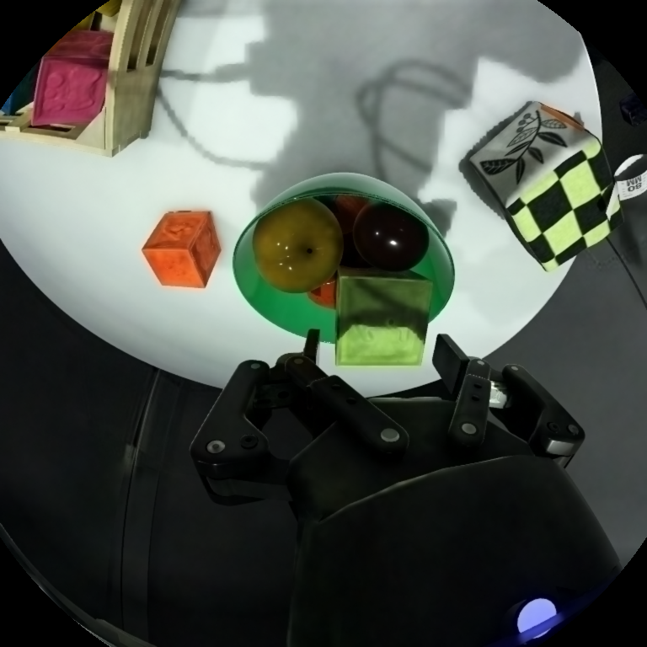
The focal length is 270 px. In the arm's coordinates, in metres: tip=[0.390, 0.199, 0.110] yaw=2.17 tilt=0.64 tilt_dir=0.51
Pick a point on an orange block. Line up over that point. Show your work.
Orange block: at (180, 259)
Going straight down, the gripper lands at: (377, 288)
Gap right in the image ≈ -0.169 m
Gap up in the image ≈ 0.003 m
Image right, in the arm's axes = (cos(yaw), sin(yaw)) = (cos(2.17), sin(2.17)) = (-0.564, 0.826)
Image up, in the arm's axes = (-sin(yaw), cos(yaw)) = (-0.826, -0.564)
Move = gap right · image right + gap up · image up = -0.169 · (-0.564, 0.826) + 0.003 · (-0.826, -0.564) = (0.093, -0.141) m
New position = tip + move = (0.390, 0.199) + (0.093, -0.141) = (0.483, 0.058) m
Distance to move = √(0.093² + (-0.141)²) = 0.169 m
Lined up already (within 0.02 m)? 0.169 ≥ 0.02, so no
